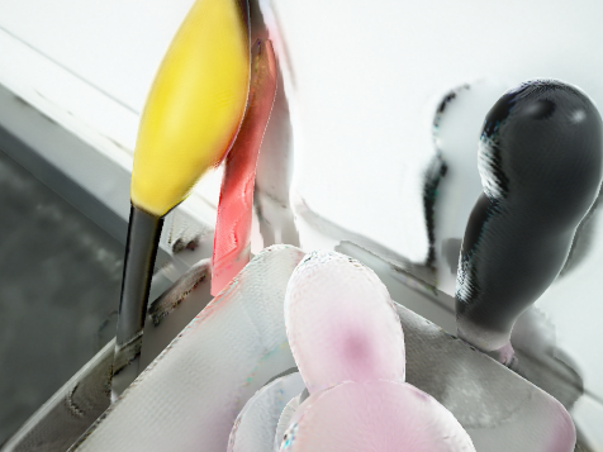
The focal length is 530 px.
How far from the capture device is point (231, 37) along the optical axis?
13.6 cm

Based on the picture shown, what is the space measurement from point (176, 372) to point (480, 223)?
0.074 m

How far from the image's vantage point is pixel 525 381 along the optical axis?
4.93 inches

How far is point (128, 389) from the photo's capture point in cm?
12.3

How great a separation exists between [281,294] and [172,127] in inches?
2.07

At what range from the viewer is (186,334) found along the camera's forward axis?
13.0 centimetres

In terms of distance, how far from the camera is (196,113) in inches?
5.43

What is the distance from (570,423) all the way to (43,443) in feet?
0.470

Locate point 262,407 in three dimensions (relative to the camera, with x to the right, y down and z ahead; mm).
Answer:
(-7, 34, 98)

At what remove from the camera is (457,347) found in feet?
0.419

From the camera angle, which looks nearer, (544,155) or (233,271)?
(544,155)

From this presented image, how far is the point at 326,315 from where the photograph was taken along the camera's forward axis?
71 mm

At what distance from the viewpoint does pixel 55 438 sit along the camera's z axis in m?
0.159

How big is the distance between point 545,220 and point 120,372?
132mm

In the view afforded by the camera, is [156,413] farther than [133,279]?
No

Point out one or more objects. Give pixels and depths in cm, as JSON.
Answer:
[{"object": "dark rounded handle", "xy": [503, 243], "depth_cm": 10.4}]

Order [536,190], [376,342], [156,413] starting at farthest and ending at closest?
[156,413] → [536,190] → [376,342]

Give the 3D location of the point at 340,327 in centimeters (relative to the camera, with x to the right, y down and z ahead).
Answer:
(0.5, 1.3, 6.9)
